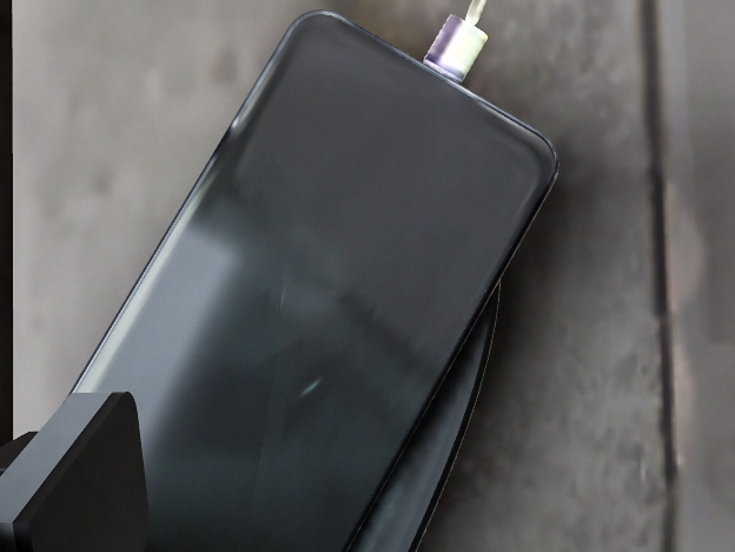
Operator: Less than 200 millimeters between the lens and the spot at pixel column 561, row 264?
1) No
2) Yes
Robot: 1
Operator: Say the depth of the spot at pixel column 290, row 475.
1) 177 millimeters
2) 264 millimeters
3) 392 millimeters
Robot: 2
Operator: What is the direct line distance between the white charging cable located at column 451, row 45 and the spot at pixel column 553, row 543?
1) 128 millimeters
2) 66 millimeters
Robot: 1
Operator: Depth to the white charging cable located at column 451, row 45, please.
1) 275 millimeters
2) 577 millimeters
3) 131 millimeters
Robot: 1
Operator: I want to know how far the spot at pixel column 553, row 543 is from the camera.
1) 166 millimeters
2) 298 millimeters
3) 92 millimeters
Robot: 2
Operator: depth of the spot at pixel column 520, row 323
1) 92 millimeters
2) 303 millimeters
3) 167 millimeters
Robot: 2
Operator: I need the actual distance from the spot at pixel column 290, row 475 to the spot at pixel column 447, row 97, not the on-screen one.
1) 166 millimeters
2) 94 millimeters
Robot: 2
Operator: What's the distance from my viewpoint to the spot at pixel column 111, row 27?
1) 952 millimeters
2) 307 millimeters
3) 1676 millimeters
4) 540 millimeters
Robot: 2
